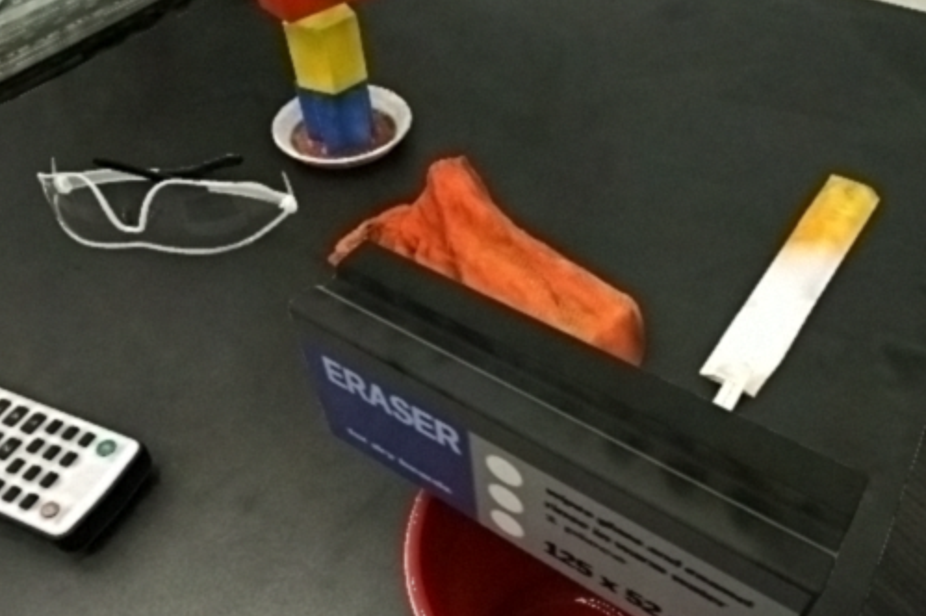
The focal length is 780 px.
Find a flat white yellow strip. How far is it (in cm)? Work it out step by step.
Location: (767, 314)
Edge pixels: (764, 276), (811, 307)
Span in pixels = √((811 − 764)² + (307 − 276)²) = 56 px
Physical span ≈ 3.0 cm
Distance from the camera = focal length × physical span ÷ span in pixels = 780 × 3.0 ÷ 56 = 41.8 cm
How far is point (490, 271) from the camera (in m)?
0.369
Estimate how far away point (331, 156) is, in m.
0.484
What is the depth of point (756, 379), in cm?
37.0
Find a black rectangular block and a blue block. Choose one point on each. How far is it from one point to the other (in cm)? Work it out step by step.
Black rectangular block: at (507, 399), depth ≈ 16.1 cm
Blue block: at (333, 115), depth ≈ 46.8 cm
Difference in the image plane ≈ 18.2 cm
Depth difference = 46.8 − 16.1 = 30.7 cm
Total distance = √(difference in the image plane² + depth difference²) = √(18.2² + 30.7²) = 35.7 cm
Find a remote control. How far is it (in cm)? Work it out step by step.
Location: (13, 483)
Edge pixels: (3, 524), (50, 404)
Span in pixels = √((50 − 3)² + (524 − 404)²) = 129 px
Physical span ≈ 5.4 cm
Distance from the camera = focal length × physical span ÷ span in pixels = 780 × 5.4 ÷ 129 = 32.7 cm
